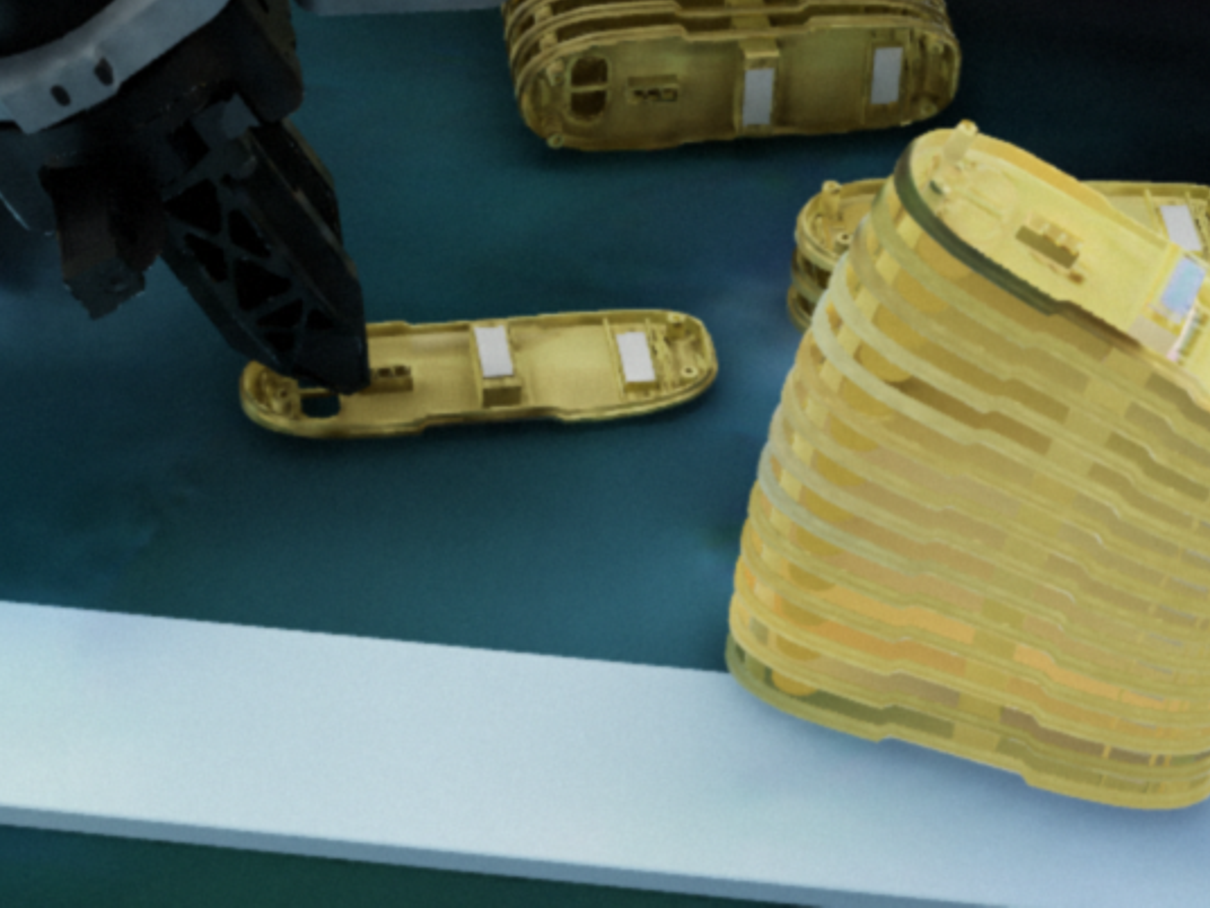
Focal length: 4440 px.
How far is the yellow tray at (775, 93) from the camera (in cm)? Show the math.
True size ≈ 9.9 cm
Edge pixels: (517, 98), (959, 64)
Size in pixels = √((959 - 517)² + (98 - 64)²) = 443 px
Distance = focal length · true size / size in pixels = 4440 · 9.9 / 443 = 99.2 cm
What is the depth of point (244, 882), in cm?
82.3
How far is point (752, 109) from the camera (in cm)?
97.9
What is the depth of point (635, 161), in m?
0.984
